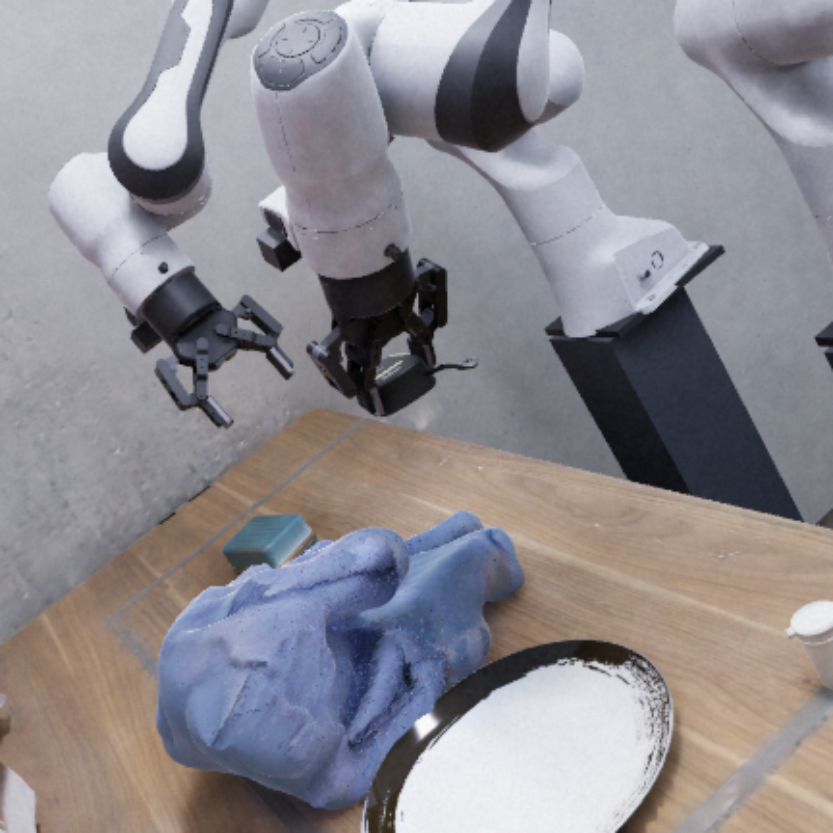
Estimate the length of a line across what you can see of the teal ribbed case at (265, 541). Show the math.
Actual size ≈ 10.4 cm
Opposite edges: (239, 568), (294, 513)
Apparent size = √((294 − 239)² + (568 − 513)²) = 78 px
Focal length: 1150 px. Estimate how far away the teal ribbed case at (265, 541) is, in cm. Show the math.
Distance = focal length × actual size ÷ apparent size = 1150 × 10.4 ÷ 78 = 153.3 cm
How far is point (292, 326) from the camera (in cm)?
193.9
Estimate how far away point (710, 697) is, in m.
0.83
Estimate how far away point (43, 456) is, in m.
1.81
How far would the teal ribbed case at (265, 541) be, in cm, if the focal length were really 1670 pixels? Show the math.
Distance = focal length × actual size ÷ apparent size = 1670 × 10.4 ÷ 78 = 222.7 cm
